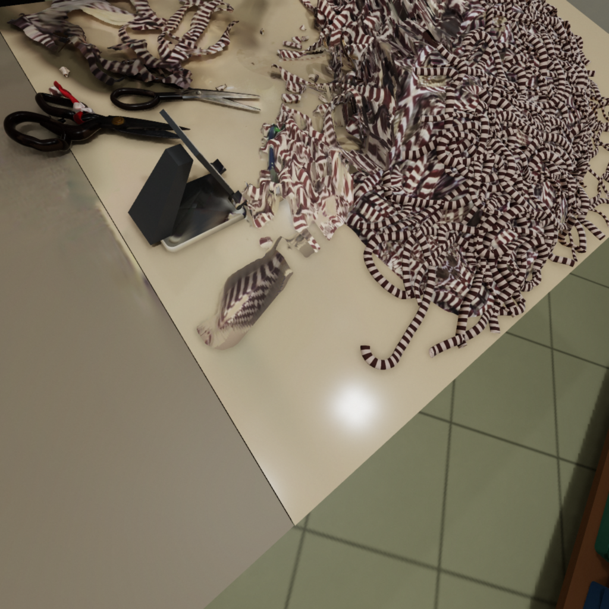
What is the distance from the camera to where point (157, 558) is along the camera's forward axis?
0.257 meters

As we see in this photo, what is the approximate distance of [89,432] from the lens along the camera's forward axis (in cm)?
28.1

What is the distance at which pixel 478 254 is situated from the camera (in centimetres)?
41.5

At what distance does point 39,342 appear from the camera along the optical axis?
0.987ft

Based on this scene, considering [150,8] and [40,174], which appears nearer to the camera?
[40,174]

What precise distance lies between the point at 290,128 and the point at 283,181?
4.15 inches

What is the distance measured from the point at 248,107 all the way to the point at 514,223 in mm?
437

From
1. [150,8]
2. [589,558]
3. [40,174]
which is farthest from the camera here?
[589,558]

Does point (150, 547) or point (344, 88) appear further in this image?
point (344, 88)

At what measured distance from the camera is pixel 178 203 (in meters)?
0.332

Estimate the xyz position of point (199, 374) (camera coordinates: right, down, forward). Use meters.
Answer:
(-0.113, 0.075, 0.317)

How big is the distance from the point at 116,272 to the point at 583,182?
78.1 centimetres

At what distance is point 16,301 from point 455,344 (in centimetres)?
50.1

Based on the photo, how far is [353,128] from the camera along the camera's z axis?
1.591 ft

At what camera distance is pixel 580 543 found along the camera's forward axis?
36.23 inches

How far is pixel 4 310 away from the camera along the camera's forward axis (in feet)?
1.003

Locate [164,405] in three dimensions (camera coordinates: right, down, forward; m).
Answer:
(-0.143, 0.103, 0.301)
